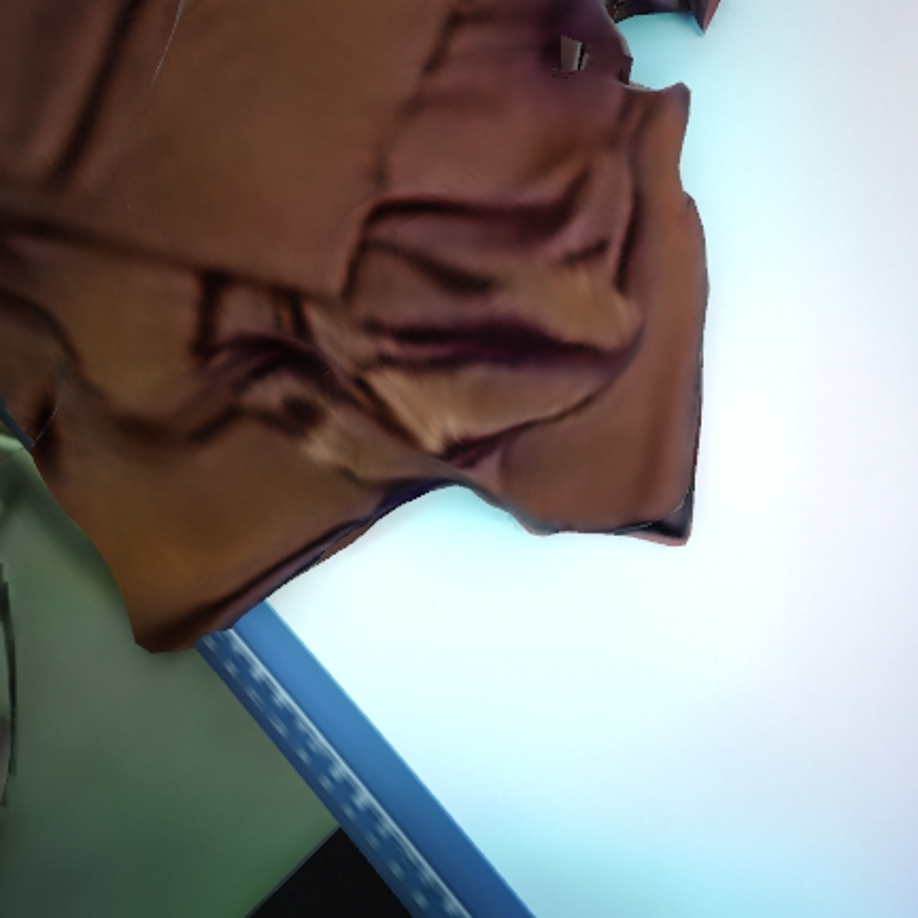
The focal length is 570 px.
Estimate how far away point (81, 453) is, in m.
0.17
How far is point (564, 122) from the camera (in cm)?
13.5
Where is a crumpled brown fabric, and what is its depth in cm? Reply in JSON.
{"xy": [591, 213], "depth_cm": 13.7}
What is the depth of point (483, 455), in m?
0.14
